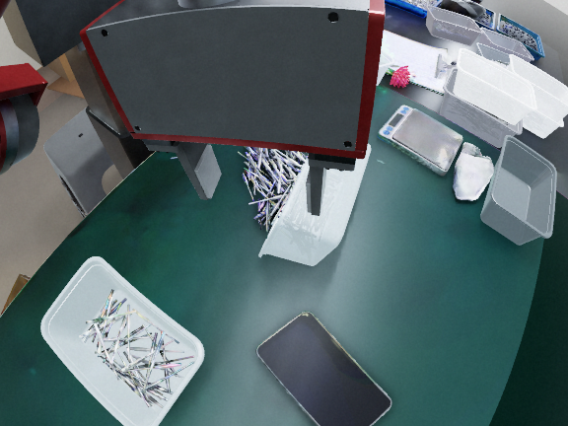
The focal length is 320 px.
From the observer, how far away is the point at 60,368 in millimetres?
296

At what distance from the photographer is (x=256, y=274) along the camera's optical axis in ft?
1.22

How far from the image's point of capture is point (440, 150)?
1.513 ft

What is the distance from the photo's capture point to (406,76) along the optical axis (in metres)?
0.56

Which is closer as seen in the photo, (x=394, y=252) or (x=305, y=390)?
(x=305, y=390)

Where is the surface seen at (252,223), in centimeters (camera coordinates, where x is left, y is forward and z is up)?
(4.0, 40.8, -1.3)

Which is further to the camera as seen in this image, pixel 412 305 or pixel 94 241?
pixel 94 241

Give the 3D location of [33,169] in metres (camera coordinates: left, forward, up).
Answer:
(1.457, 1.435, 0.244)

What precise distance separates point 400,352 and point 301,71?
321 mm

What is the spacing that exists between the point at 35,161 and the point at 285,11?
201.2cm

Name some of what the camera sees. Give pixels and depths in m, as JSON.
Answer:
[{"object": "stacked white box", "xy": [487, 90], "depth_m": 0.438}, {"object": "black phone", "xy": [322, 365], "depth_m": 0.309}, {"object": "clear box", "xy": [513, 188], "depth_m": 0.446}, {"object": "digital scale", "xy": [412, 122], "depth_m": 0.492}]

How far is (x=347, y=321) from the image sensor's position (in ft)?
1.13

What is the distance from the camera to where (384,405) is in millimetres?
284

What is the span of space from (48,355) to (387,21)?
1054 mm

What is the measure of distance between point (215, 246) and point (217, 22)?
1.009 feet

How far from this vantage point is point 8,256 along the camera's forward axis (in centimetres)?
115.8

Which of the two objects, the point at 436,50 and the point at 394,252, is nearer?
the point at 394,252

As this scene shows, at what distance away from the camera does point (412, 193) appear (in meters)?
0.44
